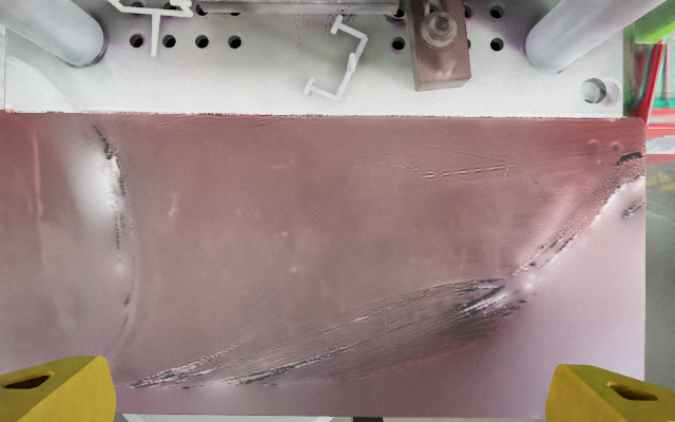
<question>Quick check: how far is the brown clamp at pixel 438,50 from the spot at 366,25?</question>
<answer>6.3 centimetres</answer>
<question>How much distance separates the camera from the brown clamp at pixel 438,50?</question>
<answer>37.8 centimetres</answer>
<question>What's the depth of the white branched rod at pixel 149,11 in this frame?</question>
<answer>40.0 centimetres</answer>
<question>In this picture, how far from the camera is the spot at 69,415?</question>
<answer>8.4 centimetres</answer>
<question>What's the depth of the spot at 187,13 in this frame?</question>
<answer>39.3 centimetres</answer>
